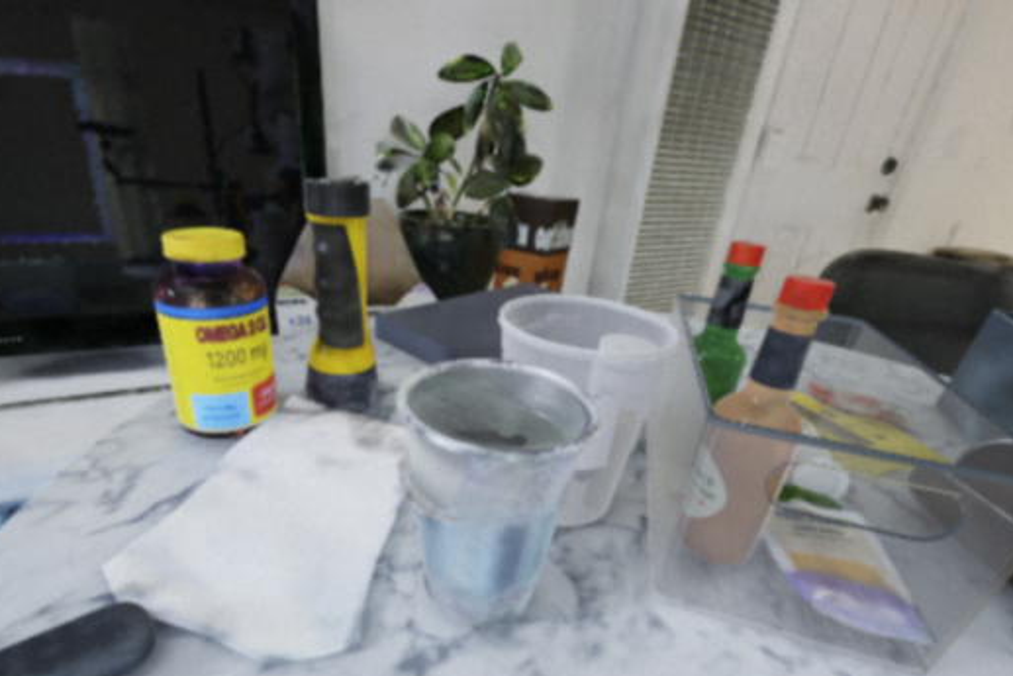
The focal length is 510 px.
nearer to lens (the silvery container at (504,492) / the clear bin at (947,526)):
the silvery container
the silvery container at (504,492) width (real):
3.2 inches
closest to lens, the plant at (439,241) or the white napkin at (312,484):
the white napkin
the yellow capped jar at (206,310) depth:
14.6 inches
